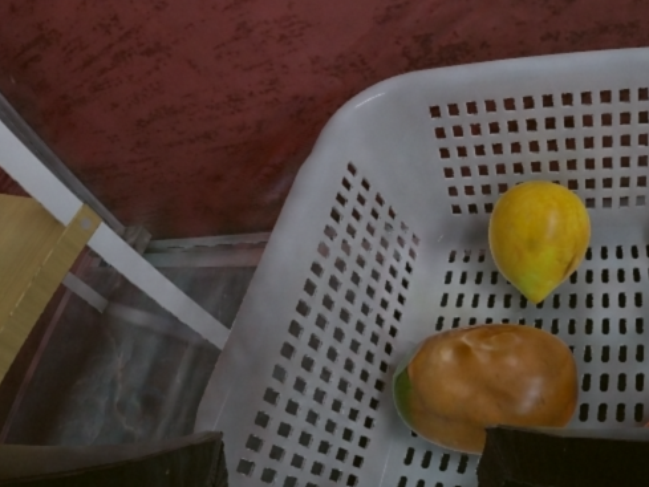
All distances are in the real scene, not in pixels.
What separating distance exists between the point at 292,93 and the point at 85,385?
293 millimetres

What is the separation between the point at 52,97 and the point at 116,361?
0.240 meters

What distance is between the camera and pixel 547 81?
0.687 ft

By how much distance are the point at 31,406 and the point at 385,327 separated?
346 mm

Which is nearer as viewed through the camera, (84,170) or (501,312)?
(501,312)

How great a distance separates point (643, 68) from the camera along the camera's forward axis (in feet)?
0.599

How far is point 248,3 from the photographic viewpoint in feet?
0.839

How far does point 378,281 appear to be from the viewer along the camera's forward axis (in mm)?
250

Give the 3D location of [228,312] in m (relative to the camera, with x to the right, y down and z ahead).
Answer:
(-0.070, 0.052, 0.343)

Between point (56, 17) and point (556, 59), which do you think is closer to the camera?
point (556, 59)

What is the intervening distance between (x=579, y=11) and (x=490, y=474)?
24.0cm

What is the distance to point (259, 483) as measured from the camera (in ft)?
0.565

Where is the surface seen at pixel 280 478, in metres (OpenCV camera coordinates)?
(-0.018, 0.098, 0.180)

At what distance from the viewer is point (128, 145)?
396 mm

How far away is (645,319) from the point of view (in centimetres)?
20.8

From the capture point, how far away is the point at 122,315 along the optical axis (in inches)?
15.35

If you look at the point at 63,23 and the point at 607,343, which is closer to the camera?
the point at 607,343
